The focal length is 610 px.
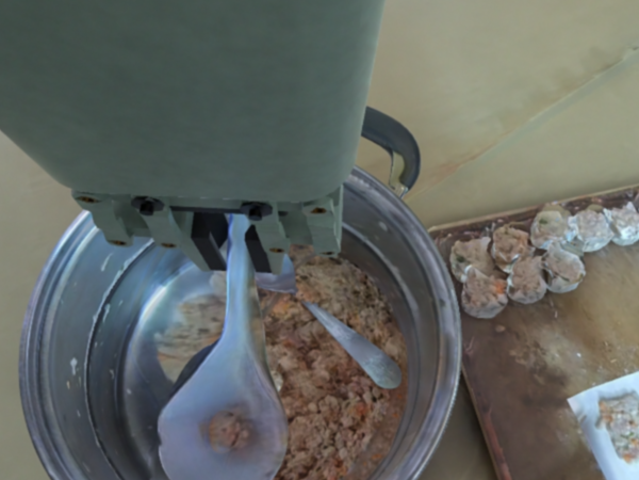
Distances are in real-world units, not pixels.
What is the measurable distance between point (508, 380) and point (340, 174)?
363mm

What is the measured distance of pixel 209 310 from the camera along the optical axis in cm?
51.2

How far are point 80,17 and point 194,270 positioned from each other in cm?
43.6

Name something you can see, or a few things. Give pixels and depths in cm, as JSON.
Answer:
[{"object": "dumpling", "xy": [487, 300], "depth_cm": 48.2}, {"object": "metal spoon", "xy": [367, 358], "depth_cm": 45.4}, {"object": "light blue spoon", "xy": [217, 408], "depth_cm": 32.0}]

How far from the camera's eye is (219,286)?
521mm

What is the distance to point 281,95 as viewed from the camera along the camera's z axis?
0.395 ft

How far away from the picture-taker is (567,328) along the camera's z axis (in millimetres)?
495

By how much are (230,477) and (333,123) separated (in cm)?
23.1

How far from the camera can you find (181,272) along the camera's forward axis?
1.719 feet

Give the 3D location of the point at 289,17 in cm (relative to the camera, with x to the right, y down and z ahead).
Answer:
(-0.5, -3.6, 9.8)

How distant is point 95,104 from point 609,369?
1.533ft

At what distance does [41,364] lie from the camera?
368 mm

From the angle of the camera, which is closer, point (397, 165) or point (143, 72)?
point (143, 72)

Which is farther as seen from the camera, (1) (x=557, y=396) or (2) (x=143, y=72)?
(1) (x=557, y=396)

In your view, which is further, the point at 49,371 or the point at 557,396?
the point at 557,396

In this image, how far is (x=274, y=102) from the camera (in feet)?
0.405

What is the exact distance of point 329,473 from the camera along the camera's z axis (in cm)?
43.0

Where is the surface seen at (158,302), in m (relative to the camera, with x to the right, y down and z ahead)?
(-0.137, 0.053, 0.514)
